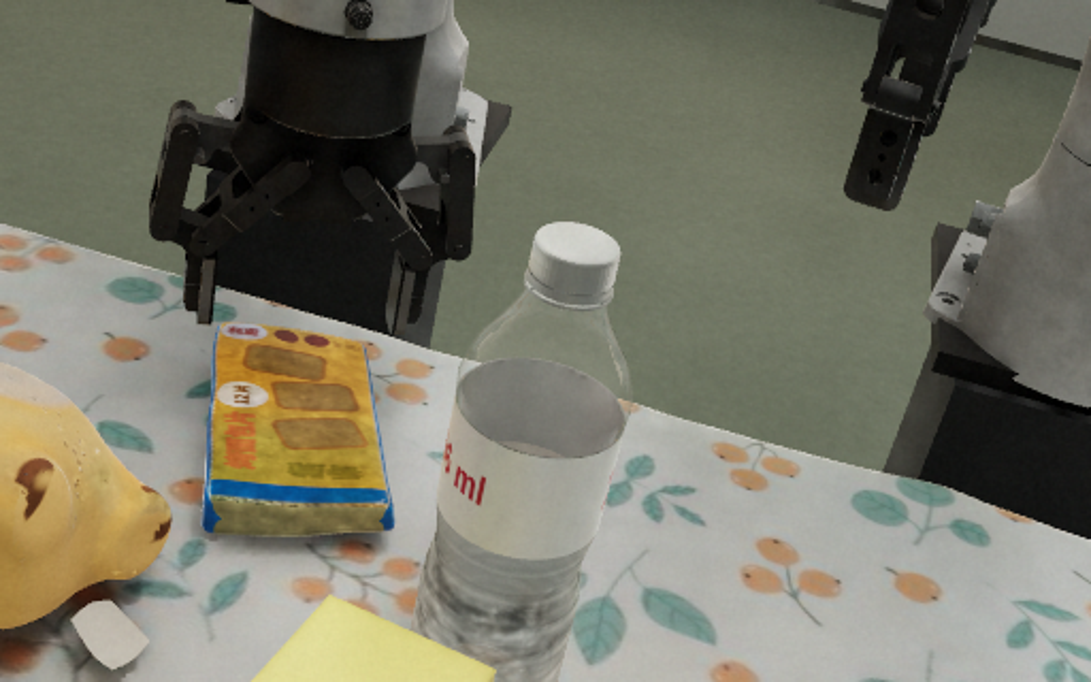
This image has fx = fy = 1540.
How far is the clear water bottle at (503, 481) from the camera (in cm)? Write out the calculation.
Actual size ≈ 6.3 cm
Edge pixels: (441, 465), (602, 508)
Apparent size = √((602 − 441)² + (508 − 465)²) = 167 px
Distance = focal length × actual size ÷ apparent size = 1540 × 6.3 ÷ 167 = 58.1 cm
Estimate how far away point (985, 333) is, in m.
0.982
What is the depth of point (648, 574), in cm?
74.4
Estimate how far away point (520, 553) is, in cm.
57.5
